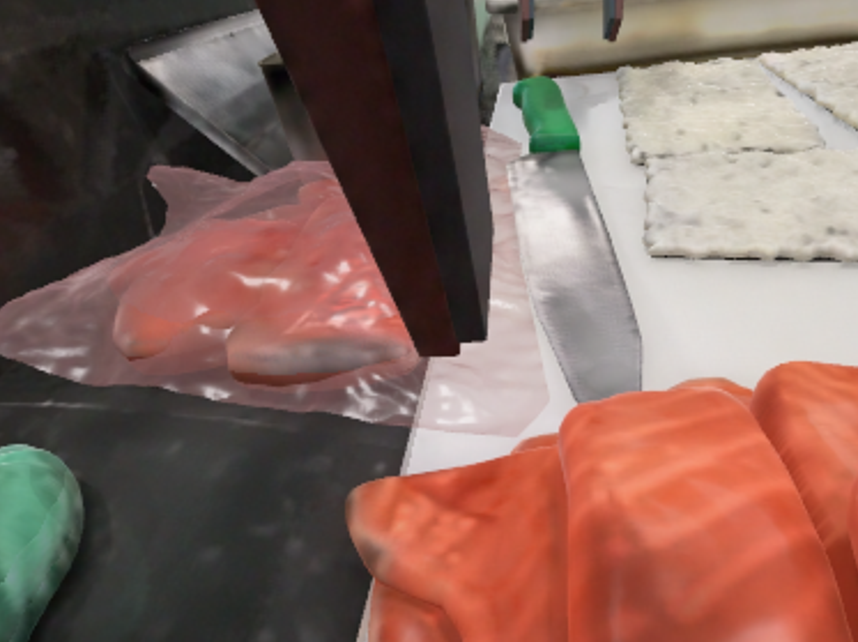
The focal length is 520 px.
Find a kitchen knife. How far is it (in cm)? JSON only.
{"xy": [567, 245], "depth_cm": 25.2}
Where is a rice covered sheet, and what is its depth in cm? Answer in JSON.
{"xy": [732, 224], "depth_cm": 24.3}
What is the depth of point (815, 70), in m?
0.383
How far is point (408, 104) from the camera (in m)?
0.034
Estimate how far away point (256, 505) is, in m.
0.175
